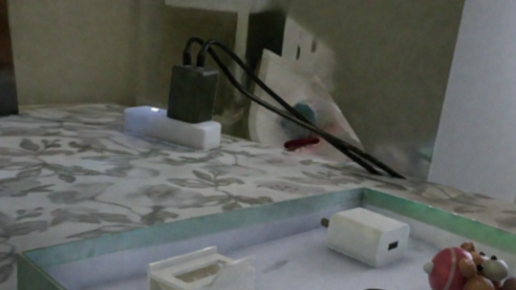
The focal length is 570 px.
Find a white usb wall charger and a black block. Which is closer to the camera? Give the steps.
White usb wall charger: at (383, 239), depth ≈ 38.4 cm
Black block: at (198, 99), depth ≈ 67.0 cm
Depths: 38.4 < 67.0
Answer: white usb wall charger
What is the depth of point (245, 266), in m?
0.293
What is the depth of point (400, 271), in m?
0.389
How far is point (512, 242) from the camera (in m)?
0.409
